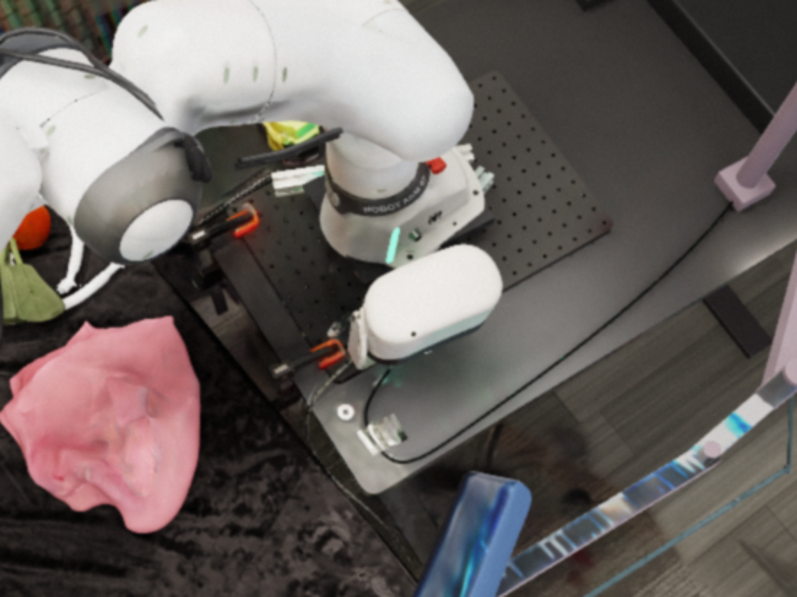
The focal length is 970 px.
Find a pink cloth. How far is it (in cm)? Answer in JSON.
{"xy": [84, 451], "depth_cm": 115.0}
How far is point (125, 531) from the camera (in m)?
1.160
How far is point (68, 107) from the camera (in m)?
0.761
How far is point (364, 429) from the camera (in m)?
1.260
